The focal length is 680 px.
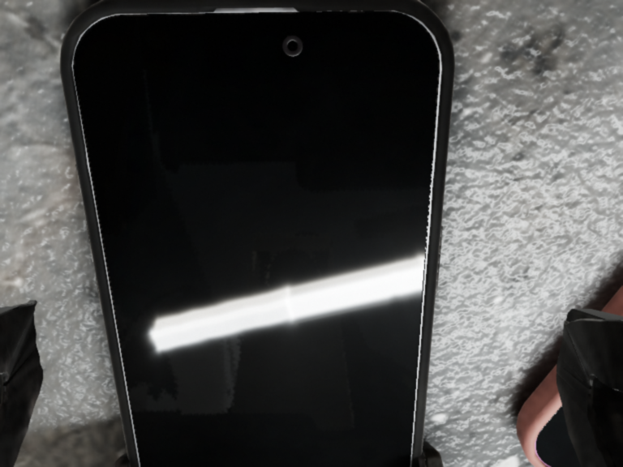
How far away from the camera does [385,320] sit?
15.5 cm

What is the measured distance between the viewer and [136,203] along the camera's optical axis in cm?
14.1

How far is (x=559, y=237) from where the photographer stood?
6.29 inches

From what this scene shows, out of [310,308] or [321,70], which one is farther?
[310,308]

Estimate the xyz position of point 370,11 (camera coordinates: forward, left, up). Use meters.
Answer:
(0.124, -0.011, 0.040)

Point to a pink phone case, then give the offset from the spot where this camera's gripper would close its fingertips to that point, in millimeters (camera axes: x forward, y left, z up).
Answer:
(531,424), offset (50, -57, -28)

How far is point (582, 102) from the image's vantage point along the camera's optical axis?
0.145 m

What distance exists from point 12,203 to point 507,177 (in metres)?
0.110

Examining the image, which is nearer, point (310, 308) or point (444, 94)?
point (444, 94)

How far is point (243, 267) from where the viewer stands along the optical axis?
14.8cm

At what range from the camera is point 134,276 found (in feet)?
0.487

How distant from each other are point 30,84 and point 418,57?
0.079 metres

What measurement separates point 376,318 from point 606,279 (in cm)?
5.8

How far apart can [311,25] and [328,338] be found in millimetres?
70

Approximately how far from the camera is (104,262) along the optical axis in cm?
14.6

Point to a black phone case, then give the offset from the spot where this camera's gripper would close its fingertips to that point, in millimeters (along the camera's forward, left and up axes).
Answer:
[68, 43], offset (4, 42, 54)

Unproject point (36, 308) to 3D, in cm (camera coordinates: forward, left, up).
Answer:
(16.3, 6.6, -1.8)

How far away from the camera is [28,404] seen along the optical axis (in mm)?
117
